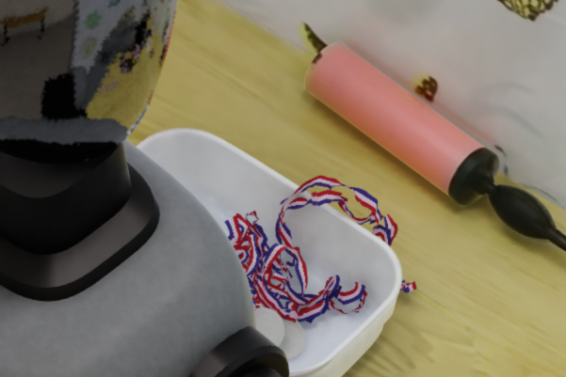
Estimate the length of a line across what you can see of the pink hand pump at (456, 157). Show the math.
Physical span ~ 4.9 cm
Endpoints: (436, 186), (471, 137)
Apparent span = sqrt((471 - 436)**2 + (186 - 137)**2) = 60 px
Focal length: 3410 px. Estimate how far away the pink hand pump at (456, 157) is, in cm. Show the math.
Distance = focal length * physical span / apparent span = 3410 * 4.9 / 60 = 278.5 cm
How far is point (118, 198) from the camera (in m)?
1.938
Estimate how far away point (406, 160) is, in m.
2.761
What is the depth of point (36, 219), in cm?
189.9
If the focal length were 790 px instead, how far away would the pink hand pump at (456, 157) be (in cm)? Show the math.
Distance = focal length * physical span / apparent span = 790 * 4.9 / 60 = 64.5 cm
